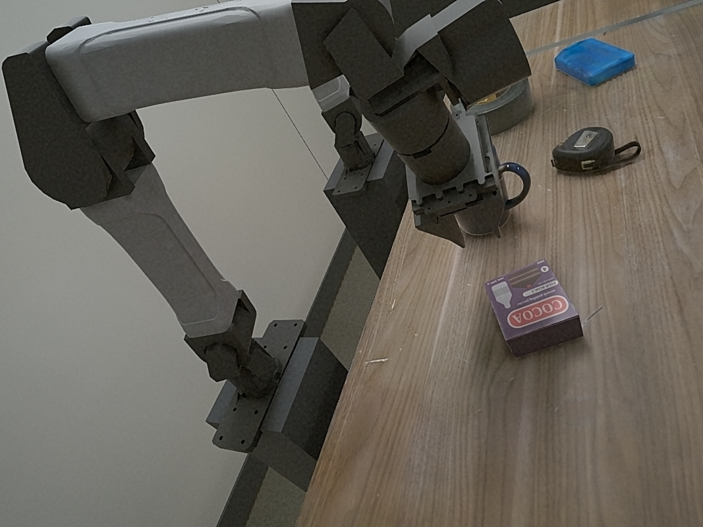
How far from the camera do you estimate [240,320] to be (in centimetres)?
55.2

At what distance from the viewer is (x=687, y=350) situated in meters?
0.413

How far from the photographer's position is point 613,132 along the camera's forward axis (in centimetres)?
65.3

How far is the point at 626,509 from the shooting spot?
0.355 metres

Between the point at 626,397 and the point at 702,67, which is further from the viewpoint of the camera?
the point at 702,67

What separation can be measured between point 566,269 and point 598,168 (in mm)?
174

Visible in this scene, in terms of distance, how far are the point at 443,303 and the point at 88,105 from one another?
0.433 m

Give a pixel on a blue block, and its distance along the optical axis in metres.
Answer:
(588,69), 0.749 metres

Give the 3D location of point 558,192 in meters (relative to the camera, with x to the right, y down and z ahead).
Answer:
(0.284, -0.098, 0.622)

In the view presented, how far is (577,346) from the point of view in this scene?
46.2cm

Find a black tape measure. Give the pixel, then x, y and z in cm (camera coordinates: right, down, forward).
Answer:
(590, 145), at (31.6, -15.6, 60.0)

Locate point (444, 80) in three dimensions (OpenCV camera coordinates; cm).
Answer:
(6.7, -13.2, 32.8)

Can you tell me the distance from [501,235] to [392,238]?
0.386 metres

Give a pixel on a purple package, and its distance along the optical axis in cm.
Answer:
(521, 313), 47.8 cm

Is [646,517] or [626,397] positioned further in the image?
[626,397]

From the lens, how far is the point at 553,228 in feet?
1.908

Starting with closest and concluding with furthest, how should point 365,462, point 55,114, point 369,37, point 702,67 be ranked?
point 369,37, point 55,114, point 365,462, point 702,67

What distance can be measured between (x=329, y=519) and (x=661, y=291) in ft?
1.338

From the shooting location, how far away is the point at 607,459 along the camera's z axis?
15.10 inches

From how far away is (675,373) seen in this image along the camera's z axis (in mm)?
404
